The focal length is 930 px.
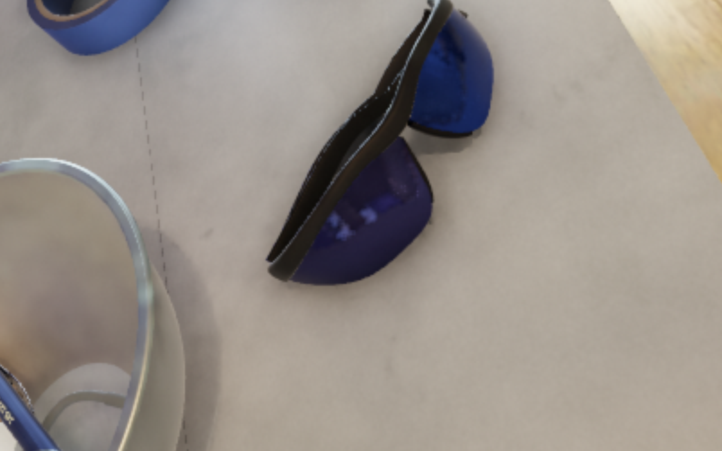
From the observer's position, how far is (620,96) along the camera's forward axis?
0.348 metres

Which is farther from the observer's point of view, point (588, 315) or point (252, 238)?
point (252, 238)

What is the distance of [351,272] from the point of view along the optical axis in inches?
14.15

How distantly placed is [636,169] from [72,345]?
0.254 m

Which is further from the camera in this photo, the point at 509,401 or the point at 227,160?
the point at 227,160

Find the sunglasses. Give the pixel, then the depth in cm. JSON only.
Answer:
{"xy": [383, 202], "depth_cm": 34.5}

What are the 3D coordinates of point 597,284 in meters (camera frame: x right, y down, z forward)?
(0.080, 0.020, 0.319)

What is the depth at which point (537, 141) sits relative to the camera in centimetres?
35.6

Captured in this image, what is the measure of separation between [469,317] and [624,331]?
5.5 centimetres

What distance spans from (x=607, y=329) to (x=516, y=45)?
5.17 inches

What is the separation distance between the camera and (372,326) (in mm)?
353

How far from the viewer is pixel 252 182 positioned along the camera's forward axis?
16.43 inches

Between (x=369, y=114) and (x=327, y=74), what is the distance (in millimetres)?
48

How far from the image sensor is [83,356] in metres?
0.413

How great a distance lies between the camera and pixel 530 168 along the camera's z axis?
1.155 feet

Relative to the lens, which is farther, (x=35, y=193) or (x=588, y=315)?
(x=35, y=193)

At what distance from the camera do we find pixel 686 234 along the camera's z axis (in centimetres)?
31.2

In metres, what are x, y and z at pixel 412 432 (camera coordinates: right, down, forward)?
(0.018, 0.072, 0.326)
